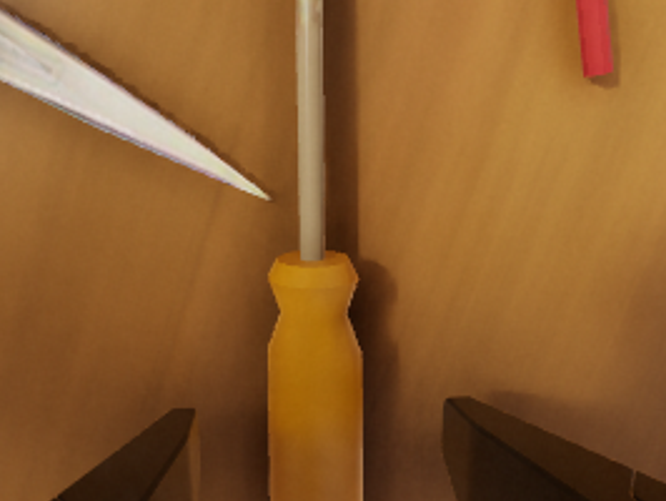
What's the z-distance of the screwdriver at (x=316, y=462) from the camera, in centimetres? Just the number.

10.8

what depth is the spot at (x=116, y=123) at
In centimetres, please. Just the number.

10.3

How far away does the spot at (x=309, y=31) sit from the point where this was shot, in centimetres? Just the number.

9.9

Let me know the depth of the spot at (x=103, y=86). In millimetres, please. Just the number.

101

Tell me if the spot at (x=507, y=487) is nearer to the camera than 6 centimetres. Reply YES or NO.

NO.

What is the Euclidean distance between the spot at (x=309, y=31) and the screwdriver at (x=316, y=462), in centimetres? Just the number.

6.7

